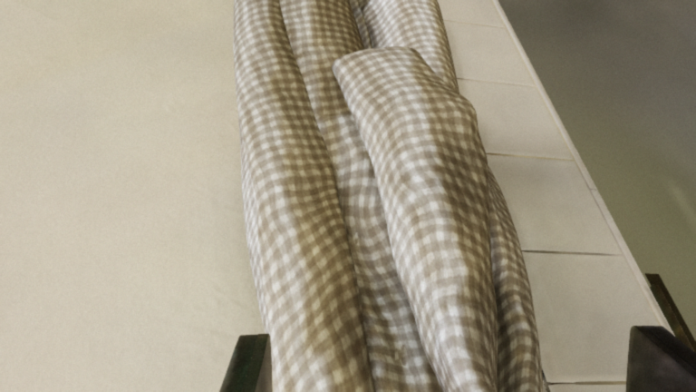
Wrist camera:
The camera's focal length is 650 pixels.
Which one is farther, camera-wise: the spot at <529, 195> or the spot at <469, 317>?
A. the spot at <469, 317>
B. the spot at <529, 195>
B.
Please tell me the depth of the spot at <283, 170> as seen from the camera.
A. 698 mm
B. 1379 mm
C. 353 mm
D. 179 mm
C.
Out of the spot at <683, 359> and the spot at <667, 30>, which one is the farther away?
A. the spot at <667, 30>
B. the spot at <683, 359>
A.
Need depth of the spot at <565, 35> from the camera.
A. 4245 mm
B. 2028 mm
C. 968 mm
C.
